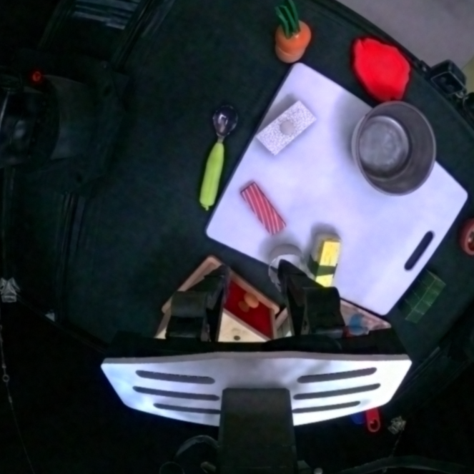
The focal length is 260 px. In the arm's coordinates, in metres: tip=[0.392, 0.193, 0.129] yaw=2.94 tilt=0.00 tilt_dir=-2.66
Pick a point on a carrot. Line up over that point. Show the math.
Carrot: pixel (300, 36)
Going straight down, the gripper lands at: (254, 213)
Offset right in the image ≈ 0.048 m
Offset up in the image ≈ 0.217 m
Image right, in the arm's axes = (cos(yaw), sin(yaw)) = (cos(2.94), sin(2.94)) = (-0.980, 0.200)
Image up, in the arm's axes = (-sin(yaw), cos(yaw)) = (-0.200, -0.980)
Move = offset right × image right + offset up × image up = 0.048 × (-0.980, 0.200) + 0.217 × (-0.200, -0.980) = (-0.090, -0.203) m
Target = tip + move = (0.392, 0.193) + (-0.090, -0.203) = (0.302, -0.010) m
Length of the move = √((-0.090)² + (-0.203)²) = 0.222 m
Lined up before moving (within 0.02 m)? 0.222 ≥ 0.02, so no
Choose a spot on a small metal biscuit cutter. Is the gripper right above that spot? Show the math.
Small metal biscuit cutter: pixel (277, 250)
Going straight down, the gripper lands at: (254, 213)
Offset right in the image ≈ 0.031 m
Offset up in the image ≈ -0.053 m
Image right, in the arm's axes = (cos(yaw), sin(yaw)) = (cos(2.94), sin(2.94)) = (-0.980, 0.200)
Image up, in the arm's axes = (-sin(yaw), cos(yaw)) = (-0.200, -0.980)
Move = offset right × image right + offset up × image up = 0.031 × (-0.980, 0.200) + (-0.053) × (-0.200, -0.980) = (-0.020, 0.058) m
Target = tip + move = (0.392, 0.193) + (-0.020, 0.058) = (0.372, 0.251) m
Length of the move = √((-0.020)² + 0.058²) = 0.061 m
Lined up (within 0.02 m)? 0.061 ≥ 0.02, so no
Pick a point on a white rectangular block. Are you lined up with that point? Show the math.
White rectangular block: pixel (272, 132)
Going straight down, the gripper lands at: (254, 213)
Offset right in the image ≈ 0.022 m
Offset up in the image ≈ 0.109 m
Image right, in the arm's axes = (cos(yaw), sin(yaw)) = (cos(2.94), sin(2.94)) = (-0.980, 0.200)
Image up, in the arm's axes = (-sin(yaw), cos(yaw)) = (-0.200, -0.980)
Move = offset right × image right + offset up × image up = 0.022 × (-0.980, 0.200) + 0.109 × (-0.200, -0.980) = (-0.043, -0.102) m
Target = tip + move = (0.392, 0.193) + (-0.043, -0.102) = (0.349, 0.091) m
Length of the move = √((-0.043)² + (-0.102)²) = 0.111 m
Lined up (within 0.02 m)? 0.111 ≥ 0.02, so no
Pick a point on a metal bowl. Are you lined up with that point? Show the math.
Metal bowl: pixel (400, 132)
Going straight down, the gripper lands at: (254, 213)
Offset right in the image ≈ 0.207 m
Offset up in the image ≈ 0.124 m
Image right, in the arm's axes = (cos(yaw), sin(yaw)) = (cos(2.94), sin(2.94)) = (-0.980, 0.200)
Image up, in the arm's axes = (-sin(yaw), cos(yaw)) = (-0.200, -0.980)
Move = offset right × image right + offset up × image up = 0.207 × (-0.980, 0.200) + 0.124 × (-0.200, -0.980) = (-0.228, -0.080) m
Target = tip + move = (0.392, 0.193) + (-0.228, -0.080) = (0.164, 0.113) m
Length of the move = √((-0.228)² + (-0.080)²) = 0.242 m
Lined up (within 0.02 m)? 0.242 ≥ 0.02, so no
